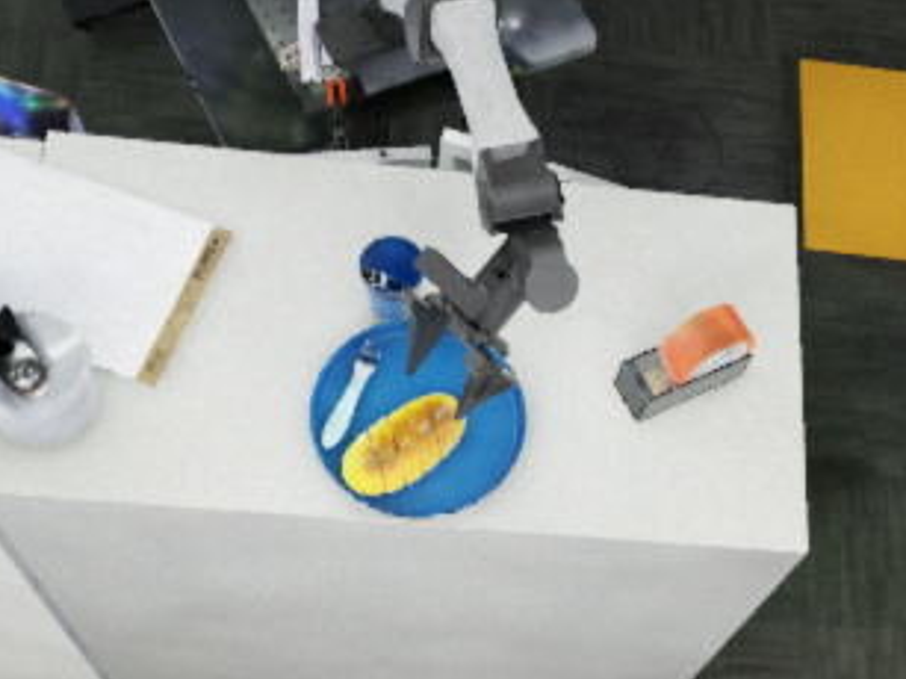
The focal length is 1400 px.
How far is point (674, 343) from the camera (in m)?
1.559
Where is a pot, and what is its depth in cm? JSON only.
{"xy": [28, 376], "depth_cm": 144.0}
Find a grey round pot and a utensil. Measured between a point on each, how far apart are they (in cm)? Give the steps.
Grey round pot: at (75, 417), depth ≈ 149.2 cm
Utensil: at (334, 438), depth ≈ 155.0 cm
Offset across the image ≈ 26.9 cm
Depth offset = 155.0 - 149.2 = 5.8 cm
Total distance = √(offset across the image² + depth offset²) = √(26.9² + 5.8²) = 27.5 cm
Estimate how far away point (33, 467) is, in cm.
150.8
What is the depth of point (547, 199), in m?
1.395
